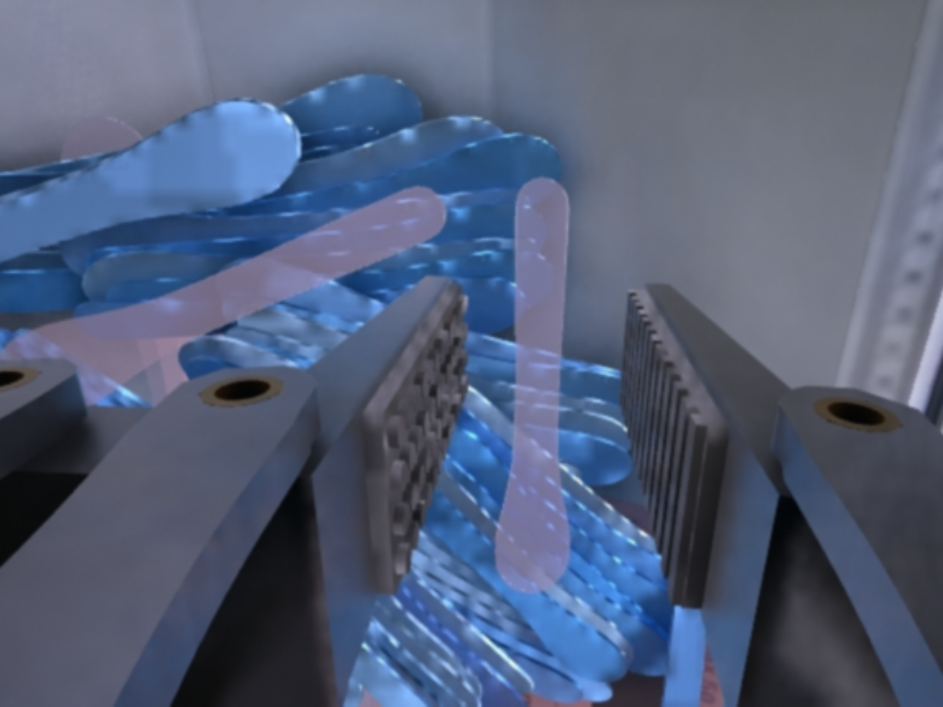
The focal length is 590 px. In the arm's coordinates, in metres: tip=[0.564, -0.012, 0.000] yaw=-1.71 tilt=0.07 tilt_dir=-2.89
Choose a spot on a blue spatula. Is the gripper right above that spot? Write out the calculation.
Blue spatula: at (215, 169)
Going straight down, the gripper lands at: (542, 277)
Offset right in the picture ≈ -0.079 m
Offset up in the picture ≈ 0.023 m
Picture right, in the arm's axes = (cos(yaw), sin(yaw)) = (cos(-1.71), sin(-1.71)) = (-0.139, -0.990)
Picture up, in the arm's axes = (-sin(yaw), cos(yaw)) = (0.990, -0.139)
Move = offset right * picture right + offset up * picture up = -0.079 * (-0.139, -0.990) + 0.023 * (0.990, -0.139) = (0.034, 0.075) m
Target = tip + move = (0.564, -0.012) + (0.034, 0.075) = (0.598, 0.063) m
Length of the move = sqrt(0.034^2 + 0.075^2) = 0.082 m
Lined up (within 0.02 m)? 0.082 >= 0.02, so no
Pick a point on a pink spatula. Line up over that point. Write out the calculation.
Pink spatula: at (518, 555)
Going straight down, the gripper lands at: (542, 277)
Offset right in the picture ≈ -0.005 m
Offset up in the picture ≈ -0.084 m
Picture right, in the arm's axes = (cos(yaw), sin(yaw)) = (cos(-1.71), sin(-1.71)) = (-0.139, -0.990)
Picture up, in the arm's axes = (-sin(yaw), cos(yaw)) = (0.990, -0.139)
Move = offset right * picture right + offset up * picture up = -0.005 * (-0.139, -0.990) + (-0.084) * (0.990, -0.139) = (-0.082, 0.017) m
Target = tip + move = (0.564, -0.012) + (-0.082, 0.017) = (0.482, 0.005) m
Length of the move = sqrt((-0.082)^2 + 0.017^2) = 0.084 m
Lined up to begin with (within 0.02 m)? 0.084 >= 0.02, so no
